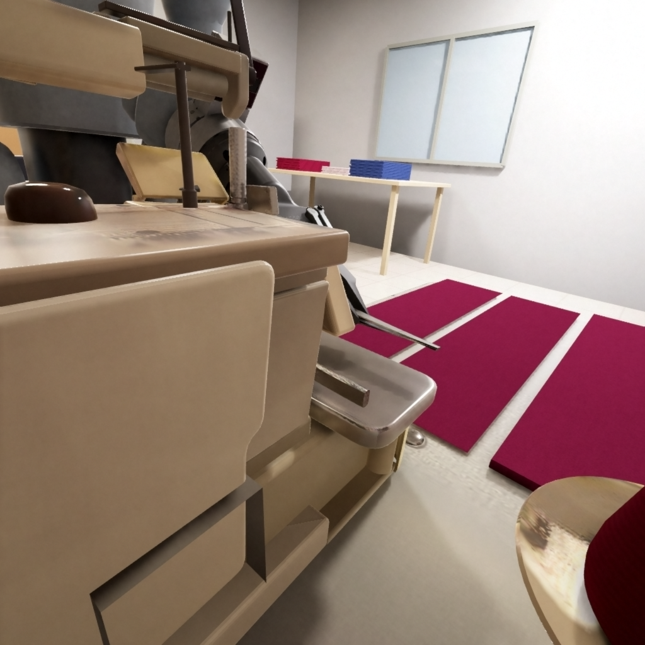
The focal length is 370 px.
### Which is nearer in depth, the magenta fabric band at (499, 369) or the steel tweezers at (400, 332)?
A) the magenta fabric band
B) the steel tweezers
B) the steel tweezers

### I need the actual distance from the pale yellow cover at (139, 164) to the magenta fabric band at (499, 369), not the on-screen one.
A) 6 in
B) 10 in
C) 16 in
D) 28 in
C) 16 in

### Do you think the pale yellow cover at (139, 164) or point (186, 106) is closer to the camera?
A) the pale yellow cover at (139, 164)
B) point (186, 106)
B) point (186, 106)

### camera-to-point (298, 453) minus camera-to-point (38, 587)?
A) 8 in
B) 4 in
B) 4 in

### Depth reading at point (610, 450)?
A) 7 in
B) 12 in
B) 12 in

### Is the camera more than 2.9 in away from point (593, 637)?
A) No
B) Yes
B) Yes

